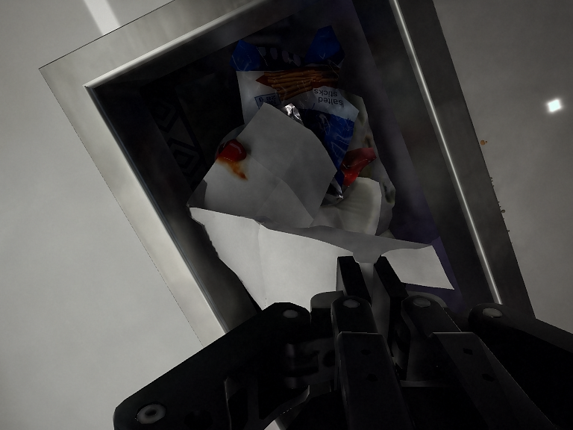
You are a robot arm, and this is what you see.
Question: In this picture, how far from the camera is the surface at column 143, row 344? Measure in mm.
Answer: Its depth is about 254 mm.

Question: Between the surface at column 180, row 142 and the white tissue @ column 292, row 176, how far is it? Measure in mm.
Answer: ~172 mm

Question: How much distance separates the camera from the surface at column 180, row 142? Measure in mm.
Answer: It's about 447 mm away.

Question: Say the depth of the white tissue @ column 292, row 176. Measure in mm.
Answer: About 329 mm.

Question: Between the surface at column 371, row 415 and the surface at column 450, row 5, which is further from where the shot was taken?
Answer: The surface at column 450, row 5 is the more distant one.

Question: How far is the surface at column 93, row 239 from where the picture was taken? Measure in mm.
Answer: It's about 235 mm away.

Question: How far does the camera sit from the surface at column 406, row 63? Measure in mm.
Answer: Depth: 221 mm.

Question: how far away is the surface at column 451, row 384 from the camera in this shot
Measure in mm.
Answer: Its depth is about 91 mm.

